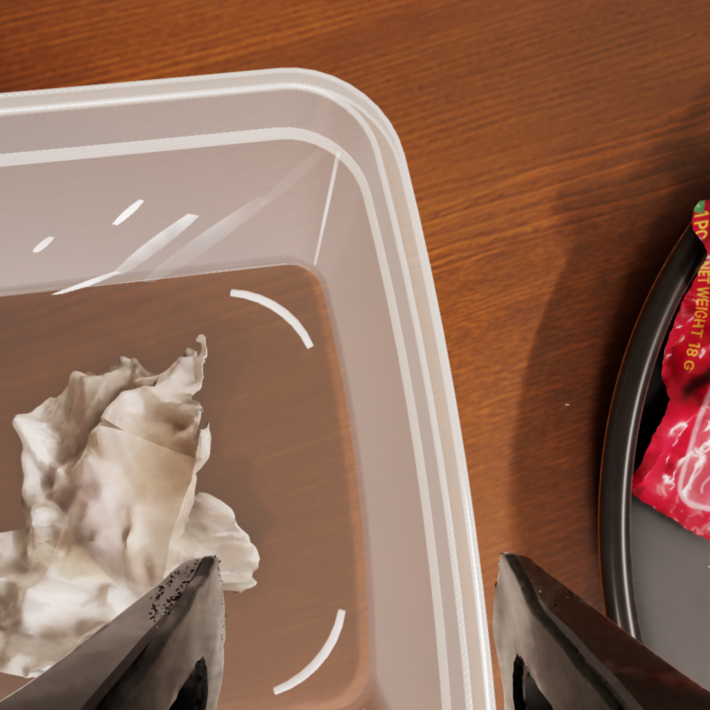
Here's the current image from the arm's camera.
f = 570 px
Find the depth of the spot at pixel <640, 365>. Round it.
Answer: 7 inches.
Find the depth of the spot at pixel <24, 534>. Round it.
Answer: 7 inches.
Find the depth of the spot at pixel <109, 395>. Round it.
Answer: 7 inches.
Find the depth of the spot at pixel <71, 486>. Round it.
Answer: 7 inches.
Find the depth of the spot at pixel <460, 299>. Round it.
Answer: 8 inches.
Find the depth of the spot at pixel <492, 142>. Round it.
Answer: 9 inches.
